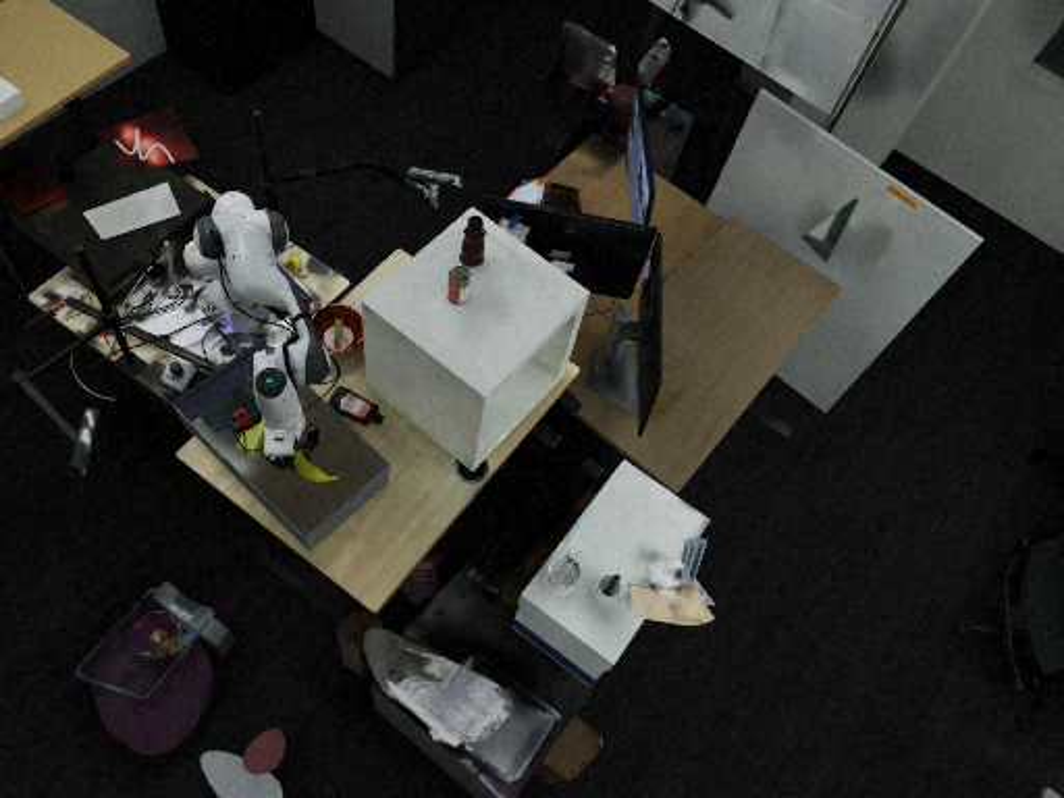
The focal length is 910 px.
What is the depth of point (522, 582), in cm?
269.9
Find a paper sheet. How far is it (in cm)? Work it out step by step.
Location: (161, 208)
Edge pixels: (93, 226), (174, 197)
Size in the image = sqrt((174 - 93)^2 + (226 - 197)^2) = 86 px
Physical size ≈ 25.6 cm
Depth = focal length * physical size / size in the image = 910 * 25.6 / 86 = 270.9 cm
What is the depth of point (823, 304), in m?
3.239
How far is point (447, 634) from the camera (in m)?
2.799
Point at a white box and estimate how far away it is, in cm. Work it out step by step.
Location: (626, 539)
Edge pixels: (548, 656), (666, 488)
Size in the image = sqrt((666 - 548)^2 + (656 - 488)^2) = 205 px
Physical size ≈ 57.9 cm
Depth = focal length * physical size / size in the image = 910 * 57.9 / 205 = 257.0 cm
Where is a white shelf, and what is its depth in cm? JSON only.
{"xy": [427, 352], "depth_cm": 211.9}
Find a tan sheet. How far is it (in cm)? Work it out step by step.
Location: (688, 607)
Edge pixels: (634, 603), (706, 605)
Size in the image = sqrt((706 - 634)^2 + (605 - 603)^2) = 72 px
Physical size ≈ 18.9 cm
Depth = focal length * physical size / size in the image = 910 * 18.9 / 72 = 238.9 cm
